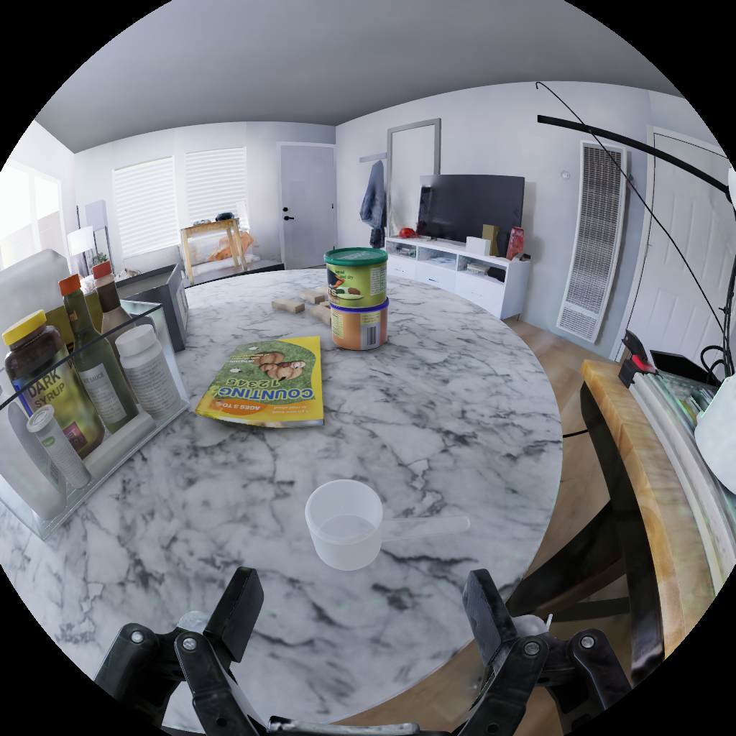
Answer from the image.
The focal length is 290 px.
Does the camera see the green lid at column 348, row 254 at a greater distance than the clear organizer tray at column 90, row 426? yes
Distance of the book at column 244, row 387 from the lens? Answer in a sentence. In camera coordinates, the book at column 244, row 387 has a depth of 30.3 cm.
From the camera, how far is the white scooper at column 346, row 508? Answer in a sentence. Seen from the camera, the white scooper at column 346, row 508 lies at a depth of 14.8 cm.
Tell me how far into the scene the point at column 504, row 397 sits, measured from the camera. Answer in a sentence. The range from the camera to the point at column 504, row 397 is 31.4 cm.
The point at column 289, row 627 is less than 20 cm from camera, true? yes
